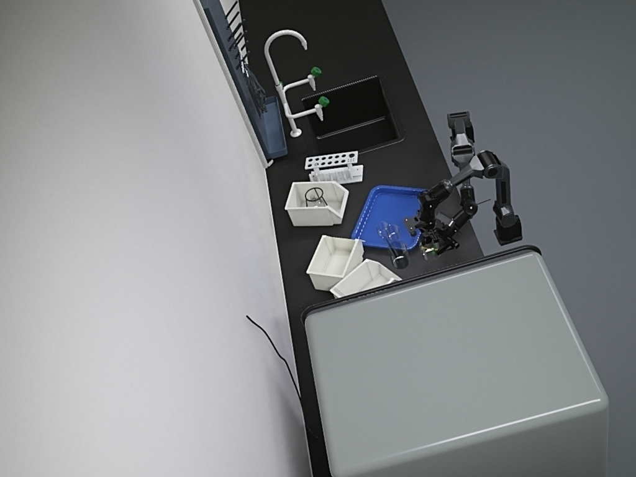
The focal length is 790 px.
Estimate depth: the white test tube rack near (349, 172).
3.50 metres

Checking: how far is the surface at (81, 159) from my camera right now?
1.36 metres

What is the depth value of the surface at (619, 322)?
3.57 metres

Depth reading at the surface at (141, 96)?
1.89 metres

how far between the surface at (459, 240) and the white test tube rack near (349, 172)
0.63 metres

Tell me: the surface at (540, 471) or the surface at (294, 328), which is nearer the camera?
the surface at (540, 471)

